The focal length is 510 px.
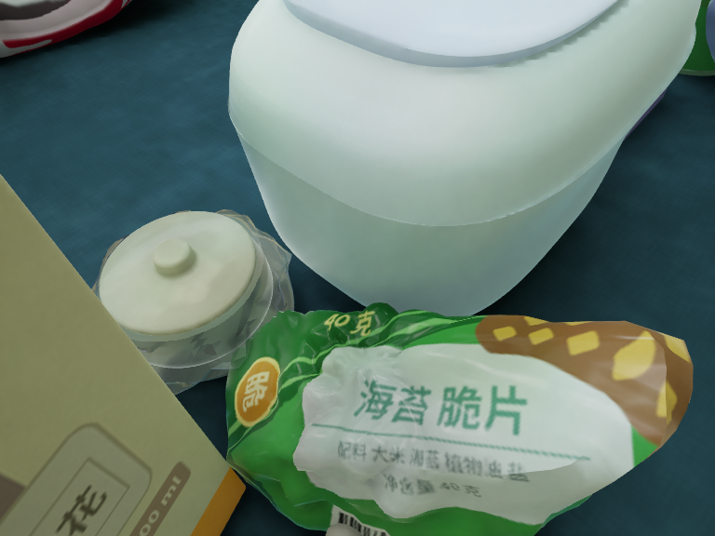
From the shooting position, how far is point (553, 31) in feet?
0.385

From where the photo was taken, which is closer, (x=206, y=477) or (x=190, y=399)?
(x=206, y=477)

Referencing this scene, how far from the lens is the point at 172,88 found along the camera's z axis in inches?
13.32

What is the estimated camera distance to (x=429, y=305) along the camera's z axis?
0.163 m

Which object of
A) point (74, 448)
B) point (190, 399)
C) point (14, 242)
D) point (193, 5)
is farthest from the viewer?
point (193, 5)

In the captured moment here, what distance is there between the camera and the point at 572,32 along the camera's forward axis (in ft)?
0.395

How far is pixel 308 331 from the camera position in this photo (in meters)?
0.164

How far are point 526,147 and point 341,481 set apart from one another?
0.319 feet

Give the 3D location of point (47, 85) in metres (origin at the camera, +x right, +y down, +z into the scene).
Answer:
(-0.214, -0.126, 0.350)

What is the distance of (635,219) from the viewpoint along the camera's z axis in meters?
0.245

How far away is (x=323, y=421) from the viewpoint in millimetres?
137

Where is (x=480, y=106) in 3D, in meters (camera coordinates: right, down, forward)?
(0.028, -0.037, 0.116)

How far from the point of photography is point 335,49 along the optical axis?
0.130 metres

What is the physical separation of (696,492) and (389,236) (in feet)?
0.448

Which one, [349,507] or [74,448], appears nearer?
[74,448]

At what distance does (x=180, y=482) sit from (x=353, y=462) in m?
0.047

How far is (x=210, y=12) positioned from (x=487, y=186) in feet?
1.213
